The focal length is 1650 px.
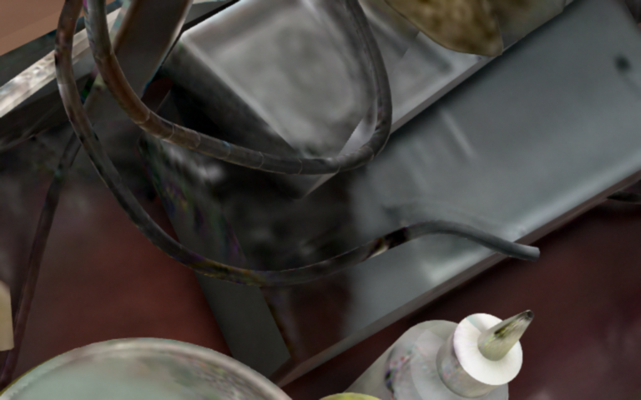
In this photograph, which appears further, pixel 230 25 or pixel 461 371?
pixel 230 25

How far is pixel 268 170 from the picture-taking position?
0.41 metres

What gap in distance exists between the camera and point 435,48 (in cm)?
48.5

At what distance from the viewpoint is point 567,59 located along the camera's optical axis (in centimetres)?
53.3

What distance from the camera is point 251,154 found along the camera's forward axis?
1.330ft

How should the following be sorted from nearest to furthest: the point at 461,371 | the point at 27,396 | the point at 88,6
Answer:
the point at 27,396, the point at 88,6, the point at 461,371

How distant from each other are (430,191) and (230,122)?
0.07m

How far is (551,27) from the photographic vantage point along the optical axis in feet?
1.76

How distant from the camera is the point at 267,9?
469 mm

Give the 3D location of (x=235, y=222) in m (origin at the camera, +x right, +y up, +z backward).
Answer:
(-0.024, -0.006, -0.463)

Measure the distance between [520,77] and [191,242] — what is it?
11.9 centimetres

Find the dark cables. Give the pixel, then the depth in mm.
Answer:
(100,32), 319 mm

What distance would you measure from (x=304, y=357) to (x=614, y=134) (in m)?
0.14

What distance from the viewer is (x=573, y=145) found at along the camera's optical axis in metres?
0.52

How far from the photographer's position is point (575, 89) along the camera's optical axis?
1.735ft

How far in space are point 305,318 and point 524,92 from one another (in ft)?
0.37

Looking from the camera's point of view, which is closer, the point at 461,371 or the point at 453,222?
the point at 461,371

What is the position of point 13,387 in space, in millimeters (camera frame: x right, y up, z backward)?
(-46, -28, -248)
